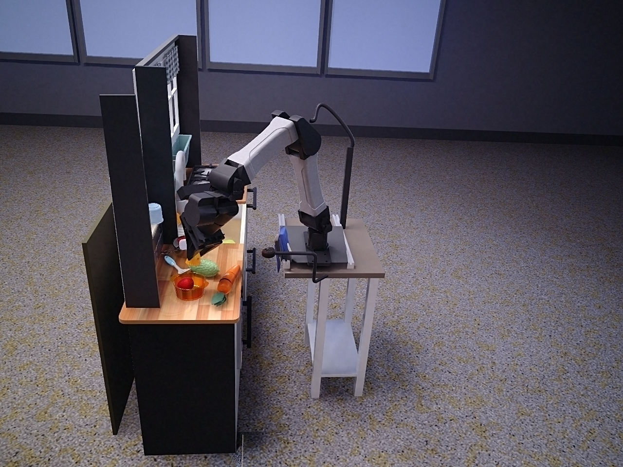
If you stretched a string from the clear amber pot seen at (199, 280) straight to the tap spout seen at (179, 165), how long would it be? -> Around 0.45 m, point to point.
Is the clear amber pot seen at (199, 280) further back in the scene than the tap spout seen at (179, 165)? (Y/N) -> N.
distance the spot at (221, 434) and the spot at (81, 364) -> Straight line: 0.66 m.
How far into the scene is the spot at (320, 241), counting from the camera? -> I'd say 1.54 m.
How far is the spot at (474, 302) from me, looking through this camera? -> About 2.35 m from the camera.
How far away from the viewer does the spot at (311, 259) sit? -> It's about 1.51 m away.
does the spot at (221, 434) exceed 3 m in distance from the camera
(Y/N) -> N.
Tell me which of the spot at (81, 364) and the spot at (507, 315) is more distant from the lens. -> The spot at (507, 315) is more distant.
